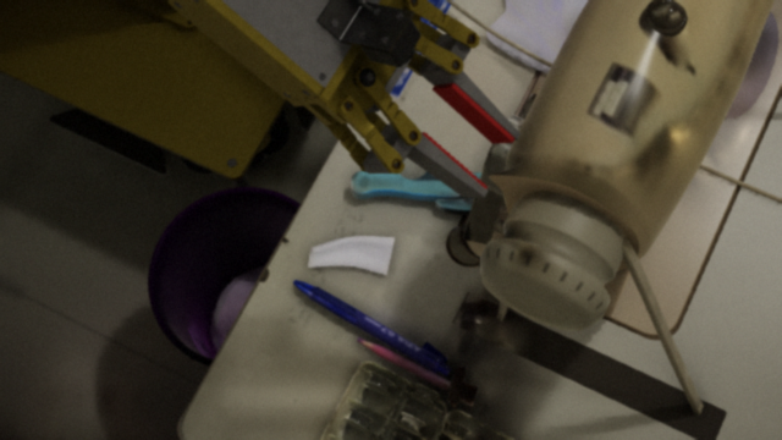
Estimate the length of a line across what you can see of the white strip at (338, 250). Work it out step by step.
Real size: about 6.3 cm
Opposite edges: (310, 248), (390, 256)
Size in the image = sqrt((390 - 310)^2 + (256 - 248)^2) = 80 px
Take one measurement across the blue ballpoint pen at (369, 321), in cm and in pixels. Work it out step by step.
Real size: about 13.7 cm
Opposite edges: (297, 280), (451, 369)
Size in the image = sqrt((451 - 297)^2 + (369 - 280)^2) = 178 px
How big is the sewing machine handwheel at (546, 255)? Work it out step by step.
Real size: about 6.8 cm
Opposite edges: (504, 234), (604, 284)
Size in the image = sqrt((604 - 504)^2 + (284 - 234)^2) = 112 px
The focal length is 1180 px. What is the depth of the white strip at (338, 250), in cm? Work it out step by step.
Depth = focal length * real size / size in the image = 1180 * 6.3 / 80 = 92.9 cm
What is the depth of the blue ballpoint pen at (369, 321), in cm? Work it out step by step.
Depth = focal length * real size / size in the image = 1180 * 13.7 / 178 = 90.8 cm
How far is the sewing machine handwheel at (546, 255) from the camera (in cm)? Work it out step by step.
Depth = focal length * real size / size in the image = 1180 * 6.8 / 112 = 71.6 cm
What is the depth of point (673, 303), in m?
0.89
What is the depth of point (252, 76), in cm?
157.2
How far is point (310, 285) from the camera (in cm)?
90.7
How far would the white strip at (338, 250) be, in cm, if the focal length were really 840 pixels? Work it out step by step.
Depth = focal length * real size / size in the image = 840 * 6.3 / 80 = 66.2 cm
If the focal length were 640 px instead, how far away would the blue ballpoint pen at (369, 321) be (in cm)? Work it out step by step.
Depth = focal length * real size / size in the image = 640 * 13.7 / 178 = 49.3 cm
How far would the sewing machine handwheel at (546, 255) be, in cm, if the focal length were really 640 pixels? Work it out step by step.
Depth = focal length * real size / size in the image = 640 * 6.8 / 112 = 38.9 cm
